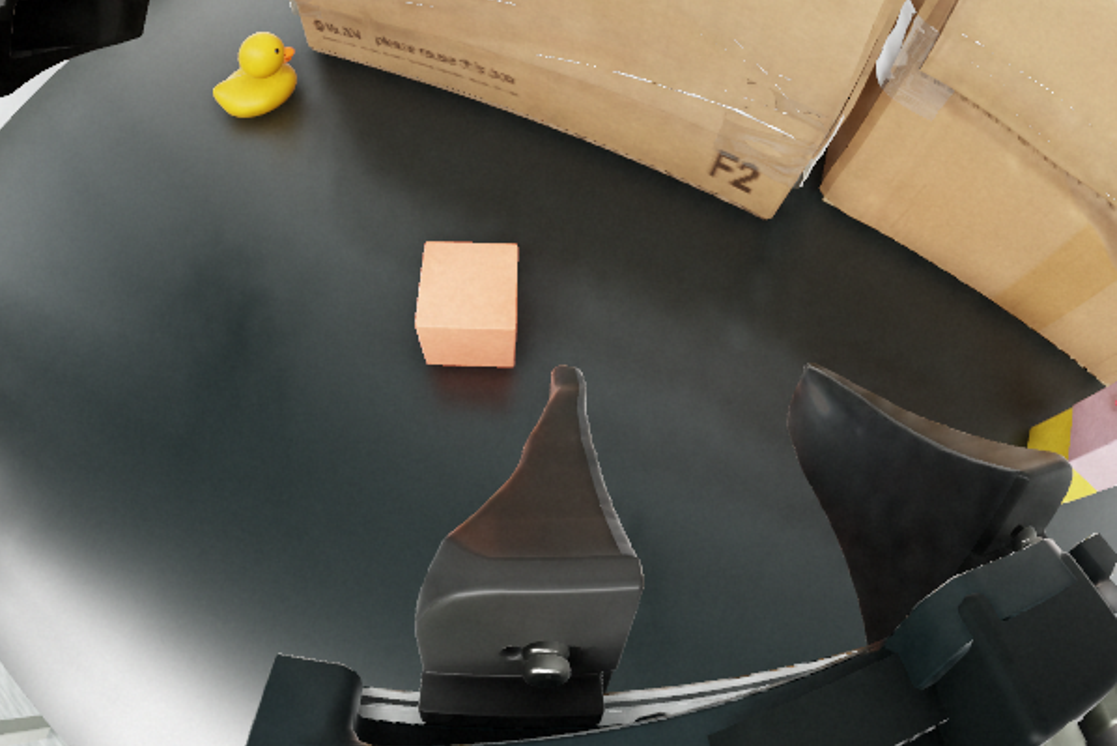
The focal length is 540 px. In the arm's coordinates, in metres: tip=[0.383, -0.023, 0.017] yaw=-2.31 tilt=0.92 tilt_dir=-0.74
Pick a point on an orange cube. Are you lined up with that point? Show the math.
Orange cube: pixel (458, 311)
Spot straight below the gripper: (624, 466)
Offset right in the image ≈ -0.062 m
Offset up in the image ≈ 0.045 m
Image right, in the arm's axes = (cos(yaw), sin(yaw)) = (cos(-2.31), sin(-2.31)) = (-0.674, -0.739)
Image up, in the arm's axes = (-sin(yaw), cos(yaw)) = (0.739, -0.674)
Move = offset right × image right + offset up × image up = -0.062 × (-0.674, -0.739) + 0.045 × (0.739, -0.674) = (0.075, 0.015) m
Target = tip + move = (0.383, -0.023) + (0.075, 0.015) = (0.458, -0.008) m
Distance to move = √(0.075² + 0.015²) = 0.076 m
Lined up (within 0.02 m)? 0.076 ≥ 0.02, so no
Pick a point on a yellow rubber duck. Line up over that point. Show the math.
Yellow rubber duck: pixel (247, 90)
Spot straight below the gripper: (624, 466)
Offset right in the image ≈ -0.202 m
Offset up in the image ≈ 0.193 m
Image right, in the arm's axes = (cos(yaw), sin(yaw)) = (cos(-2.31), sin(-2.31)) = (-0.674, -0.739)
Image up, in the arm's axes = (-sin(yaw), cos(yaw)) = (0.739, -0.674)
Move = offset right × image right + offset up × image up = -0.202 × (-0.674, -0.739) + 0.193 × (0.739, -0.674) = (0.279, 0.019) m
Target = tip + move = (0.383, -0.023) + (0.279, 0.019) = (0.662, -0.004) m
Distance to move = √(0.279² + 0.019²) = 0.280 m
Lined up before moving (within 0.02 m)? 0.280 ≥ 0.02, so no
